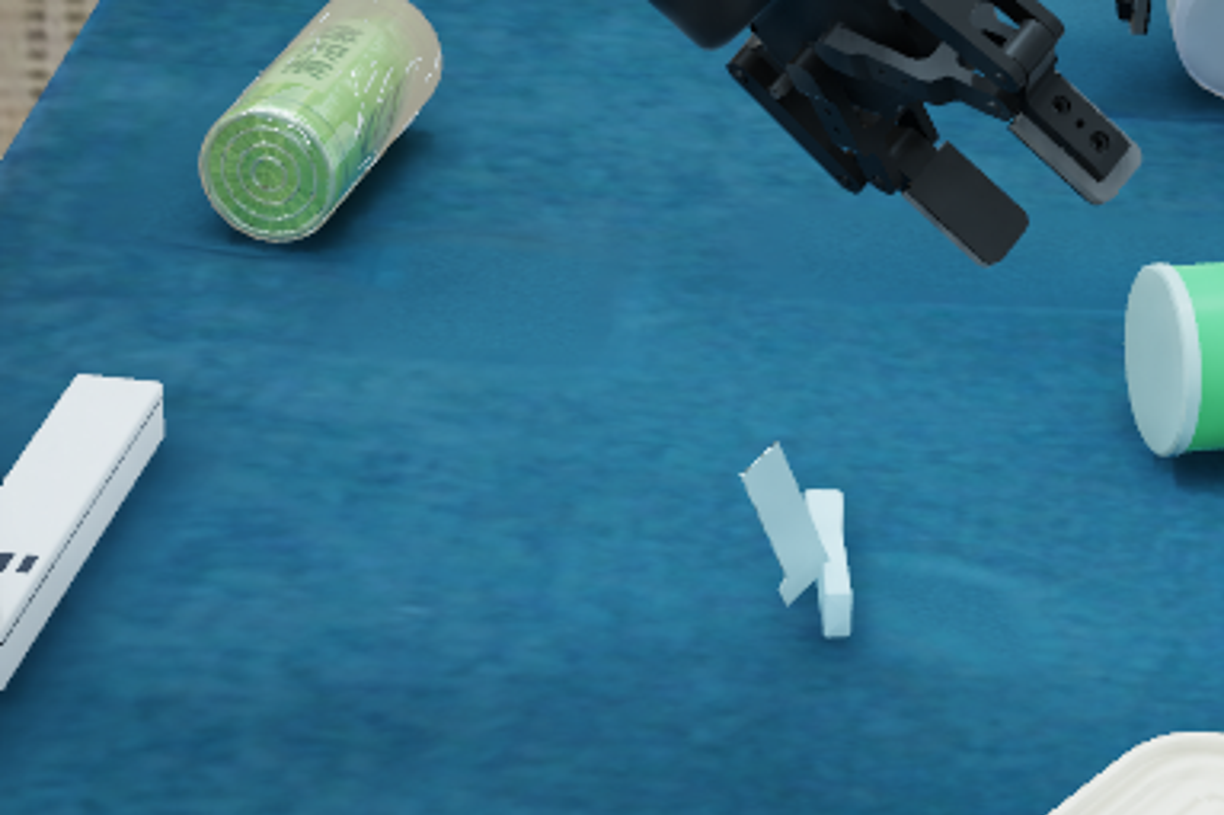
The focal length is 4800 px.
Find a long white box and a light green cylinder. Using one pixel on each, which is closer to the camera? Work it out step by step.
Long white box: at (84, 461), depth ~ 161.5 cm
Light green cylinder: at (289, 139), depth ~ 181.4 cm
Depths: 161.5 < 181.4
Answer: long white box
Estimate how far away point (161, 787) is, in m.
1.471
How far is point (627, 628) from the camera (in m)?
1.580
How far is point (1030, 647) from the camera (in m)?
1.583
